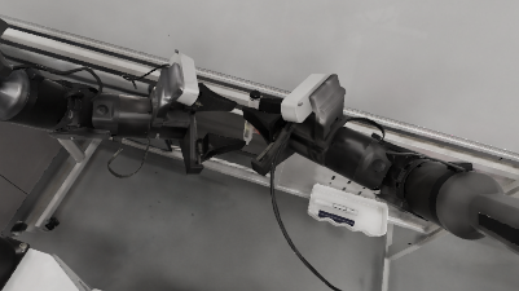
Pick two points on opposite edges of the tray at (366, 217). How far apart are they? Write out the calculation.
Real size ≈ 19.9 cm
Edges: (310, 197), (386, 221)
Size in the image = √((386 − 310)² + (221 − 197)²) = 80 px
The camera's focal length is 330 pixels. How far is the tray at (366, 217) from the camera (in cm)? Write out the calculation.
Distance = focal length × real size ÷ size in the image = 330 × 19.9 ÷ 80 = 82.1 cm
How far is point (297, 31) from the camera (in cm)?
48.6
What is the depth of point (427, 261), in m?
1.236
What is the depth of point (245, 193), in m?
1.332
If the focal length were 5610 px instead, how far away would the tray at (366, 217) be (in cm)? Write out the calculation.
Distance = focal length × real size ÷ size in the image = 5610 × 19.9 ÷ 80 = 1395.5 cm
